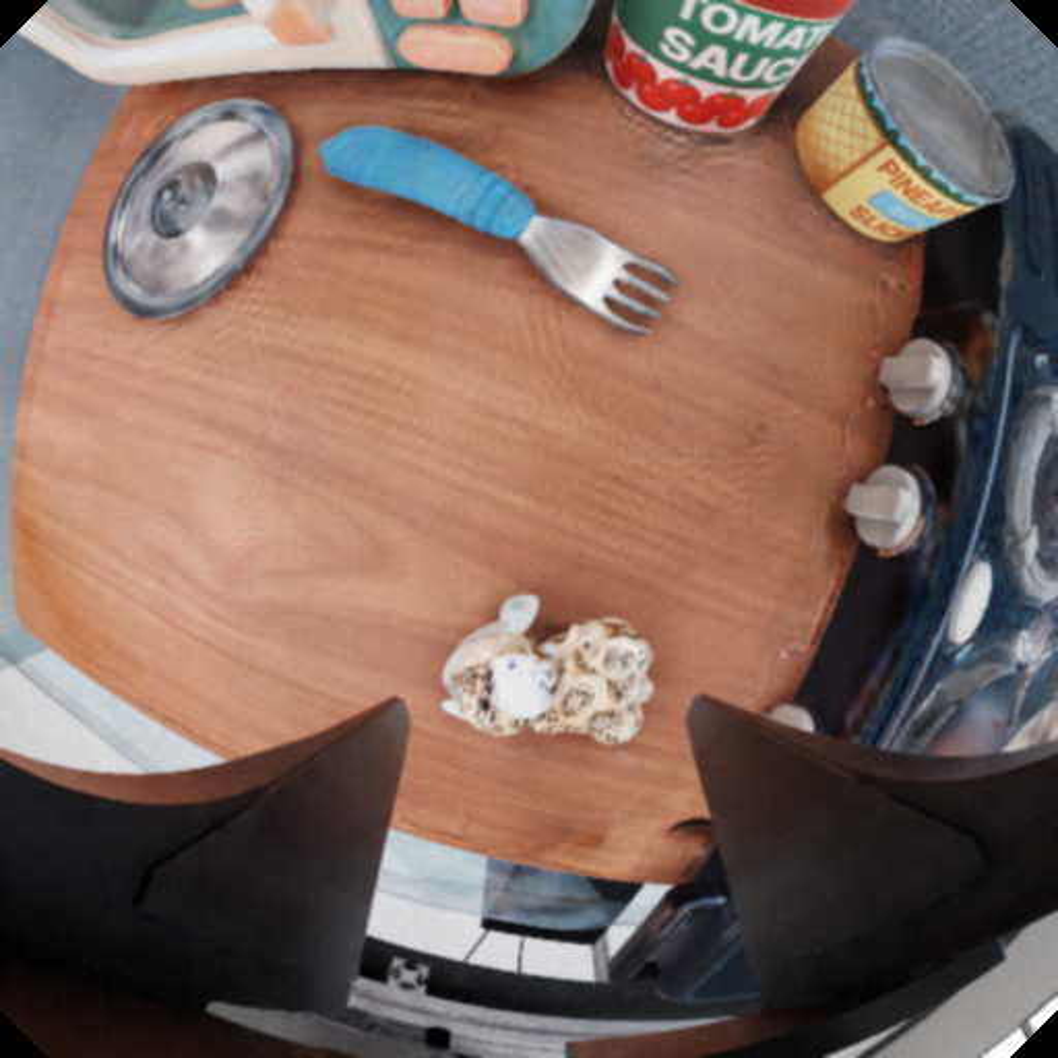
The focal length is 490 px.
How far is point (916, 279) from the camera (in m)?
0.137
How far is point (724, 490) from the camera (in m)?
0.155
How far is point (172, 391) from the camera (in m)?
0.148
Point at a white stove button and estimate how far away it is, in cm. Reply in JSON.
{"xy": [974, 610], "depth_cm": 11.7}
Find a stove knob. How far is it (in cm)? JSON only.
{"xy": [897, 505], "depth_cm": 12.4}
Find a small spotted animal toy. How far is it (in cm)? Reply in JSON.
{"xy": [596, 695], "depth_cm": 13.7}
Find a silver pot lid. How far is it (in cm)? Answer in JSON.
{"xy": [182, 209], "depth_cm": 12.8}
